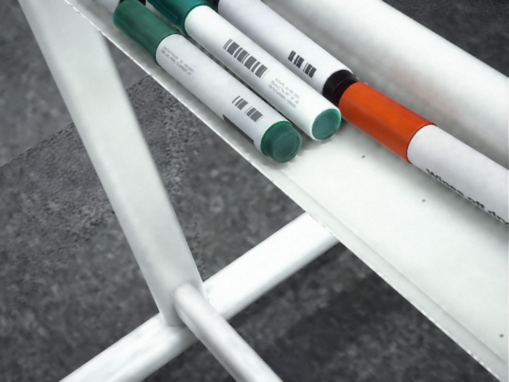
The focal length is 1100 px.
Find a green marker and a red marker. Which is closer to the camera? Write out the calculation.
Green marker: pixel (215, 31), depth ≈ 51.0 cm
Red marker: pixel (450, 156), depth ≈ 42.0 cm
Compare the depths: 42.0 < 51.0
Closer: red marker
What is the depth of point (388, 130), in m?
0.441
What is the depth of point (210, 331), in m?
1.186
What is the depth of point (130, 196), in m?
1.126
